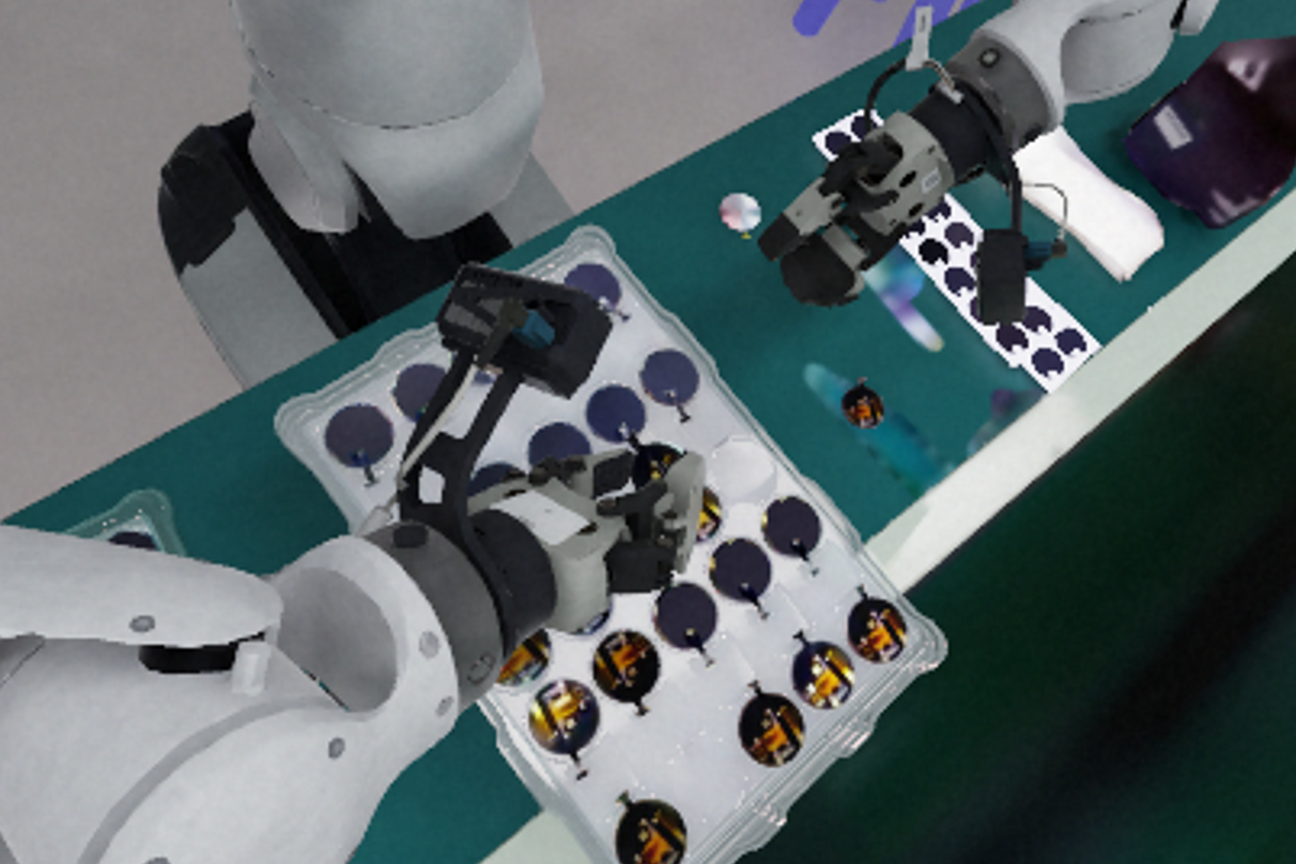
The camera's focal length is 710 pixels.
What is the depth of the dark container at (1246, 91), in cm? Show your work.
Physical size ≈ 15.3 cm
Edge pixels: (1202, 62), (1292, 167)
Size in the image = sqrt((1292 - 1202)^2 + (167 - 62)^2) = 138 px
Depth = focal length * physical size / size in the image = 710 * 15.3 / 138 = 78.7 cm
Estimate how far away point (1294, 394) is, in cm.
81.8
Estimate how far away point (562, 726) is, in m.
0.443
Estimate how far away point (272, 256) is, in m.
1.070
